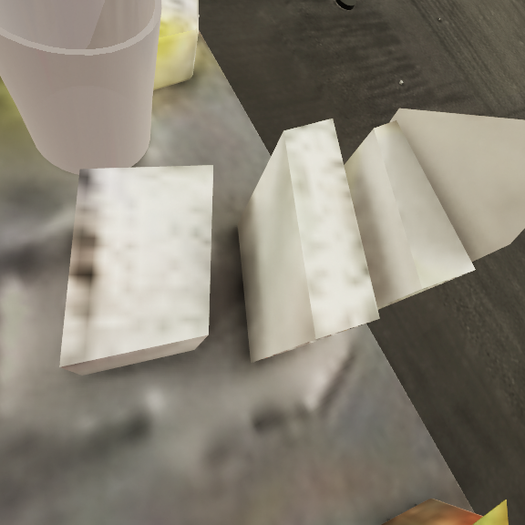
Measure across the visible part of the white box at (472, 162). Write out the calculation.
Real size: about 6.2 cm
Edge pixels: (453, 113), (506, 245)
Size in pixels = sqrt((506 - 453)^2 + (245 - 113)^2) = 142 px
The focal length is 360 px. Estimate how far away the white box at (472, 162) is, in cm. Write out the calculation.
Distance from the camera = focal length * real size / size in pixels = 360 * 6.2 / 142 = 15.7 cm
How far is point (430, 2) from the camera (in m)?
0.723
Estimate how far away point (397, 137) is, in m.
0.176
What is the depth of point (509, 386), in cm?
45.7
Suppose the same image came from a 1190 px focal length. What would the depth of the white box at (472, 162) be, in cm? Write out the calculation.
Distance from the camera = focal length * real size / size in pixels = 1190 * 6.2 / 142 = 52.0 cm
